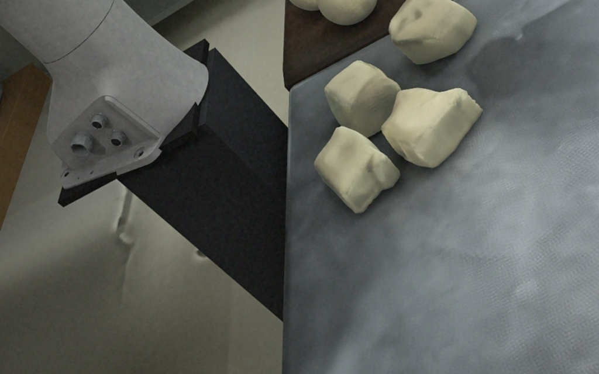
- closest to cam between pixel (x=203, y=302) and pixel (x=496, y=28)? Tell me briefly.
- Closer: pixel (x=496, y=28)
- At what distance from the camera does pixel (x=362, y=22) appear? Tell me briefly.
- 87.2 centimeters, roughly.
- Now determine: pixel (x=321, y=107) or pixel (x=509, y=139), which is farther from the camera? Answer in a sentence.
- That's pixel (x=321, y=107).
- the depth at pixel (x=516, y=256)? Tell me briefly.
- Roughly 57.1 centimeters.
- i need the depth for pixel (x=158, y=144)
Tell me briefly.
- 93.8 centimeters.
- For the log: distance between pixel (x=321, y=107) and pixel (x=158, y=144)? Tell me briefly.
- Roughly 21.7 centimeters.
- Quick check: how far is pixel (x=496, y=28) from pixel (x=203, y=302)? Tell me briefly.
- About 151.8 centimeters, straight-line.
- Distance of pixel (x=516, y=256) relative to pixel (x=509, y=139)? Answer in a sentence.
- My estimate is 11.0 centimeters.
